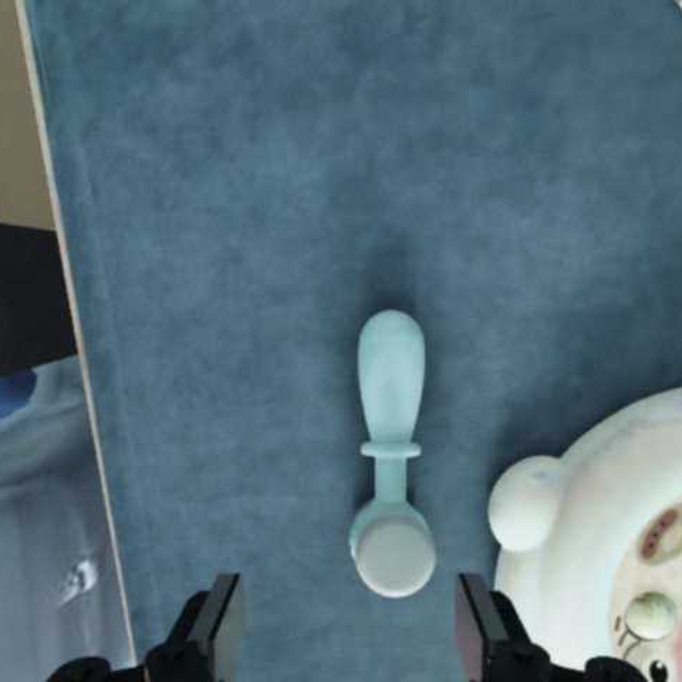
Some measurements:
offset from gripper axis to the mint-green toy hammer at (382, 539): 1.3 cm right, 1.1 cm down.
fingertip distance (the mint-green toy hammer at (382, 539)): 7.4 cm.
